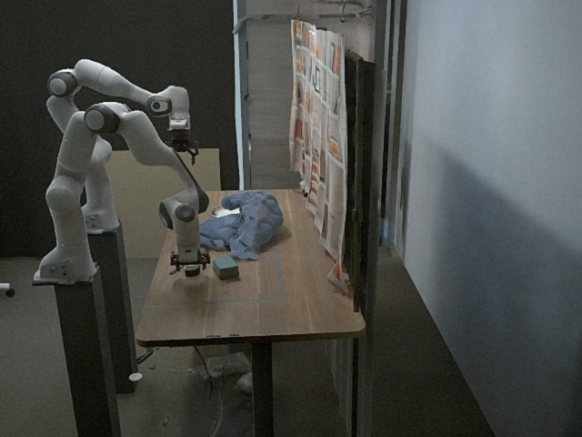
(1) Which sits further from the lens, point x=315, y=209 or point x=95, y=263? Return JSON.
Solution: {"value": "point x=315, y=209"}
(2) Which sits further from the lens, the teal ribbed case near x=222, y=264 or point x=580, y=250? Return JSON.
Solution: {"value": "teal ribbed case near x=222, y=264"}
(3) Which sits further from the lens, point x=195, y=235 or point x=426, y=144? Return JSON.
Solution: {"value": "point x=426, y=144"}
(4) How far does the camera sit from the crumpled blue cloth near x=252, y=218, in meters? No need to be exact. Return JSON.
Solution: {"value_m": 2.6}
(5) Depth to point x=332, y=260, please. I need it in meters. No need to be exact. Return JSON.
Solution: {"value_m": 2.5}
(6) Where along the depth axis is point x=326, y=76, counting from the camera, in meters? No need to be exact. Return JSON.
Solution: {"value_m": 2.5}
